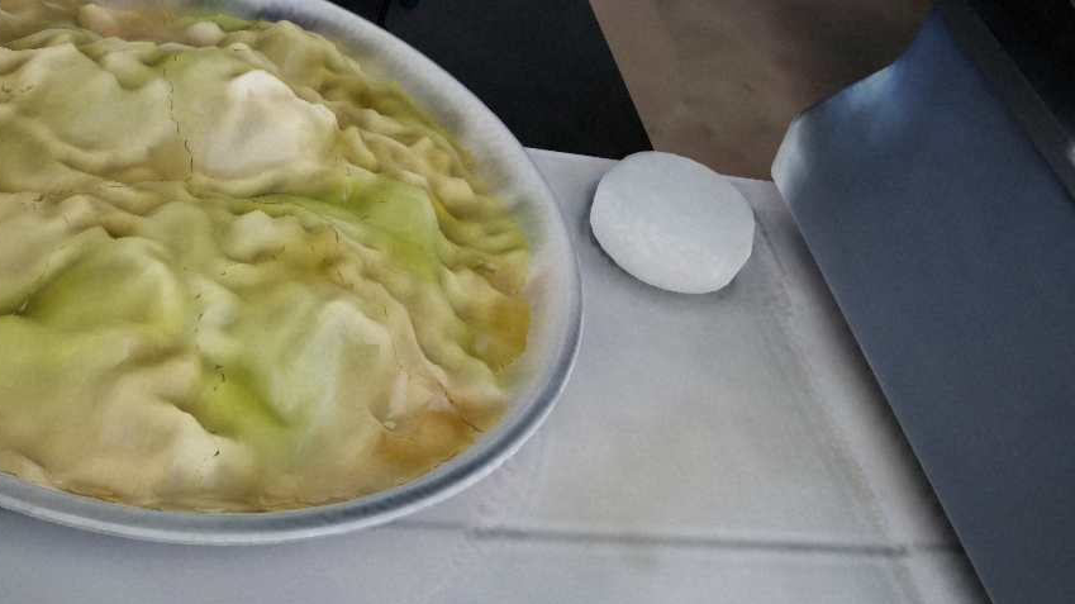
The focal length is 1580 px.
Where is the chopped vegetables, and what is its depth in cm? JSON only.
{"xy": [180, 237], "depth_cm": 30.9}
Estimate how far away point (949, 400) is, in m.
0.374
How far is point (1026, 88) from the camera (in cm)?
35.6
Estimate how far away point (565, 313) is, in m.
0.346
